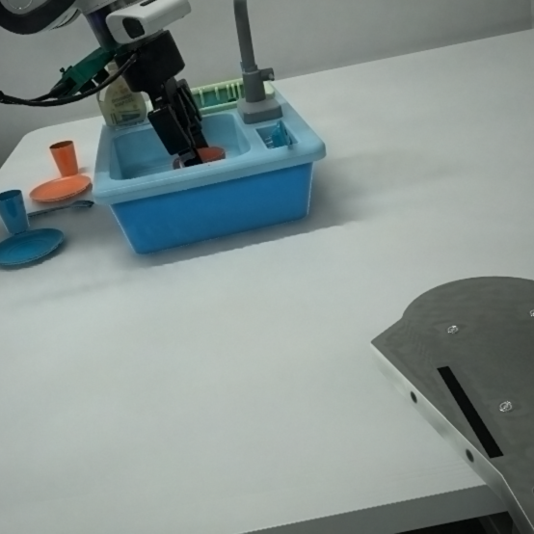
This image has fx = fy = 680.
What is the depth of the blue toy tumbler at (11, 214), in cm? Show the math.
True span ≈ 6.3 cm
Opposite edges: (5, 190), (16, 233)
Span in pixels = sqrt((16 - 5)^2 + (233 - 190)^2) = 44 px
Distance from the camera = focal length * true span / span in pixels = 680 * 6.3 / 44 = 97.4 cm
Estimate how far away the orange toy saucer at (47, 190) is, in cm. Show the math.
True span ≈ 9.7 cm
Opposite edges: (29, 196), (90, 181)
Span in pixels = sqrt((90 - 29)^2 + (196 - 181)^2) = 63 px
Distance from the camera = focal length * true span / span in pixels = 680 * 9.7 / 63 = 104.7 cm
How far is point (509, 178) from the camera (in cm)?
82.1
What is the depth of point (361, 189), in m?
0.874
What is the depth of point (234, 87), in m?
1.087
